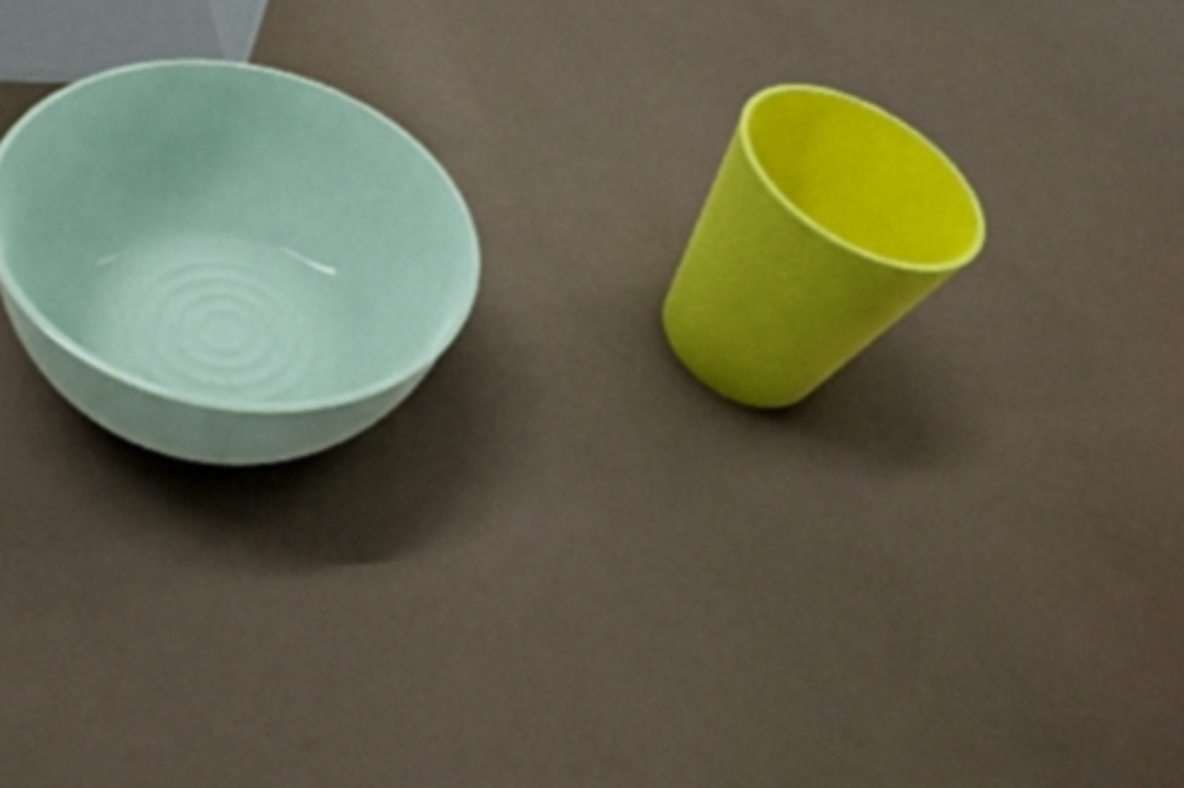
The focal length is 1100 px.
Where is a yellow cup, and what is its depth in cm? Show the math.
Pixel: (777, 294)
Endpoints: (667, 338), (917, 133)
Apparent span = √((917 − 667)² + (338 − 133)²) = 323 px
Actual span ≈ 10.1 cm
Depth = focal length × actual span / apparent span = 1100 × 10.1 / 323 = 34.4 cm
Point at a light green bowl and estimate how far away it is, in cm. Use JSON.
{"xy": [202, 214], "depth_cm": 32.4}
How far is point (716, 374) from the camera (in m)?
0.348
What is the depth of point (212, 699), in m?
0.242
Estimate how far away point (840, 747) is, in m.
0.283
